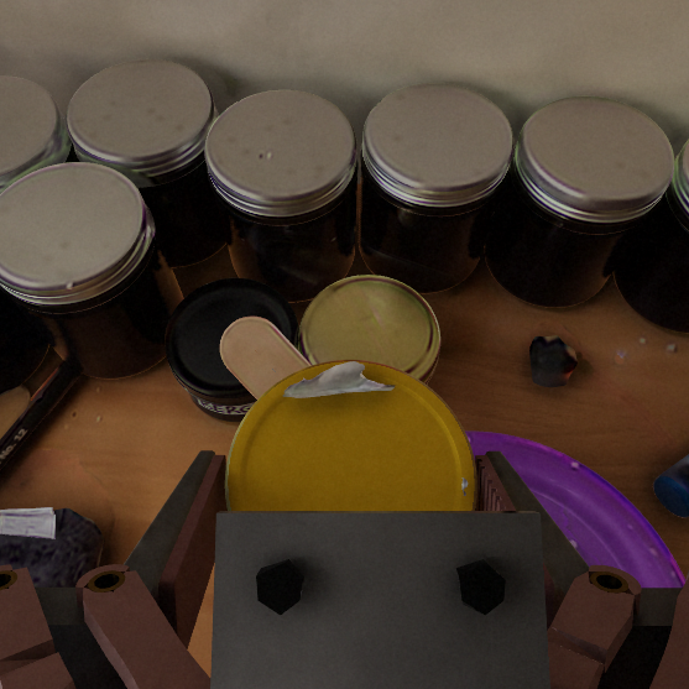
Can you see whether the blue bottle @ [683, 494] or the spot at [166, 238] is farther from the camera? spot at [166, 238]
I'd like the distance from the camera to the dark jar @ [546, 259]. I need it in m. 0.337
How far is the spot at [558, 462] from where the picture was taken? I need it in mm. 272
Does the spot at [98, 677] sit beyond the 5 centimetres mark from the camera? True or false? True
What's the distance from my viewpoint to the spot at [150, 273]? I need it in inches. 12.1
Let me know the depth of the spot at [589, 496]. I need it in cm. 26.9
